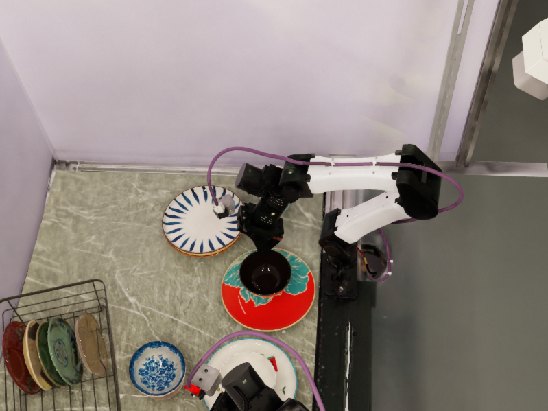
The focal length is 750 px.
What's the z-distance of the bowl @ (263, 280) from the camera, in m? About 1.72 metres from the camera.
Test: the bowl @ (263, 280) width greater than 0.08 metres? Yes.
